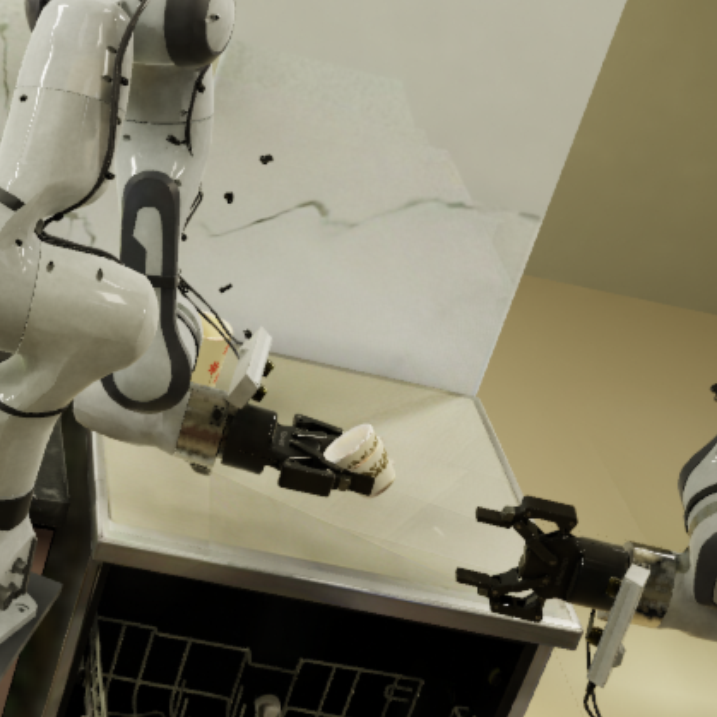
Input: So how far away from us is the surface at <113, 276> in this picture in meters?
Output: ~1.81 m
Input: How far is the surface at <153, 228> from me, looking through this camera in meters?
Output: ~2.00 m
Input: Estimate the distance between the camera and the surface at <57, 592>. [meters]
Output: ~2.00 m
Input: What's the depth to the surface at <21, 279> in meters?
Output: ~1.77 m
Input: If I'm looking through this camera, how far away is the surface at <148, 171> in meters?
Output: ~2.00 m
